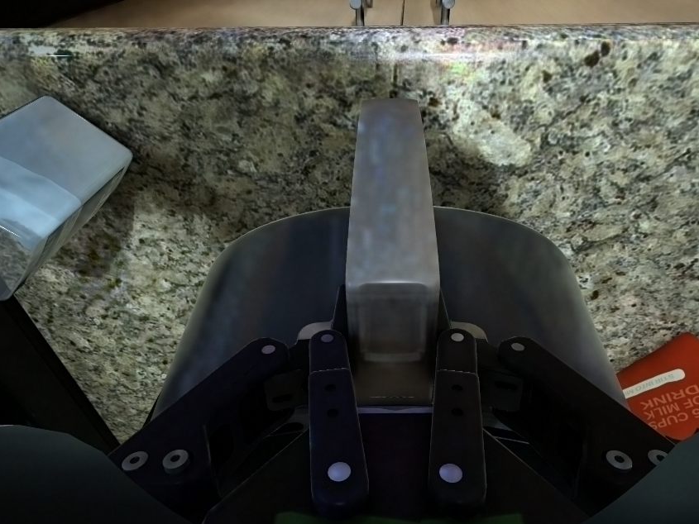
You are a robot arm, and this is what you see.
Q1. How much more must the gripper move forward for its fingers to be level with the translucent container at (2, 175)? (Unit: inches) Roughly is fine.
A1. approximately 4 in

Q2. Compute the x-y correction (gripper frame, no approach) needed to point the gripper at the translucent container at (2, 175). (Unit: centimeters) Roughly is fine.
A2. left: 24 cm, then up: 3 cm

